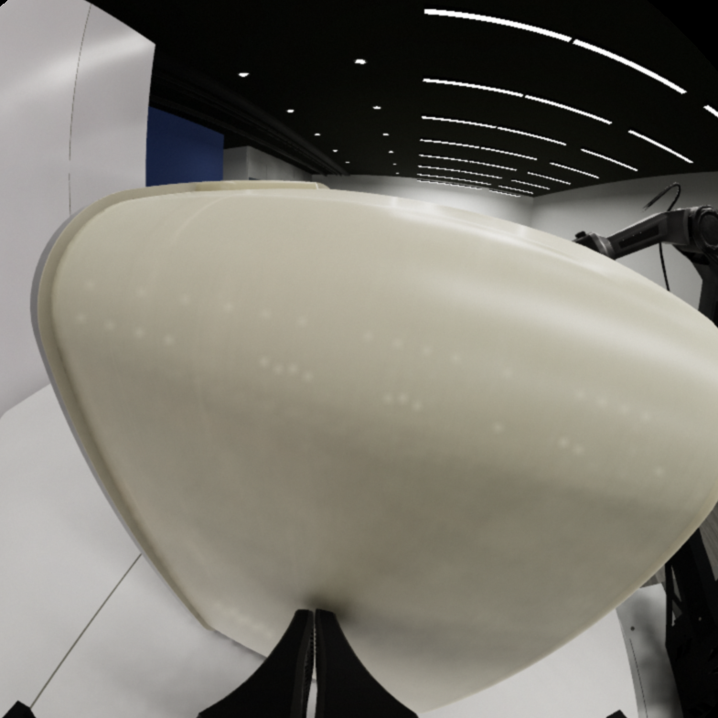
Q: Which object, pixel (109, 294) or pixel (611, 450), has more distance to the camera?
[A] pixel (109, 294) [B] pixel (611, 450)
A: [A] pixel (109, 294)
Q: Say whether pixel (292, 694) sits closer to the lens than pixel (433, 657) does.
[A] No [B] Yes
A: [B] Yes
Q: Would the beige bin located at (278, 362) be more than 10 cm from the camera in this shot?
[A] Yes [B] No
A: [B] No
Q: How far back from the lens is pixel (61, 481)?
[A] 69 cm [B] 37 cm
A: [B] 37 cm
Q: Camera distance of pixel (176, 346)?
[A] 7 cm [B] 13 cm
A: [A] 7 cm
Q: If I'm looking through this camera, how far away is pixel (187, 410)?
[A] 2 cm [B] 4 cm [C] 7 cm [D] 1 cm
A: [C] 7 cm
